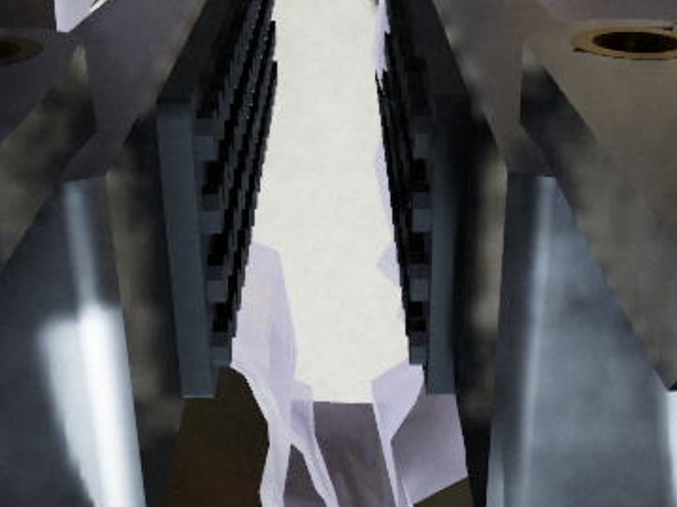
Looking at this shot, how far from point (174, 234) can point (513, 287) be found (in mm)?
23

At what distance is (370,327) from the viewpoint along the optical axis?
165 mm

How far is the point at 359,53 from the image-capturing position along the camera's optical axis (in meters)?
0.15

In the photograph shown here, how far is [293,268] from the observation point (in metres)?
0.16

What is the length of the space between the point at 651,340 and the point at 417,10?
55 mm

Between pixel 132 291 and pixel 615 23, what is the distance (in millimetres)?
27

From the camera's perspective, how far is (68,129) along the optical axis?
48mm

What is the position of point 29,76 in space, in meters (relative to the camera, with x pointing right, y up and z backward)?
(-0.013, 0.007, -0.046)

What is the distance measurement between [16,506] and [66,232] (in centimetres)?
1.6

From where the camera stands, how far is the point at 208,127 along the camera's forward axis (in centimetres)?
6.4

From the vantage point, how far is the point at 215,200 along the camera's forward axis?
6.6 cm

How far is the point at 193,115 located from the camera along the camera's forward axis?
63mm

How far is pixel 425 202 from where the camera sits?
0.07m

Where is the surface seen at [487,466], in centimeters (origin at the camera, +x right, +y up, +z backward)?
(0.8, -1.1, -5.5)

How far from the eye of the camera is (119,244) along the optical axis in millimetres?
51

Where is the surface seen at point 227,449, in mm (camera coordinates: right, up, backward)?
(-23, -40, -219)

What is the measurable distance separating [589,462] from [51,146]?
0.03 meters
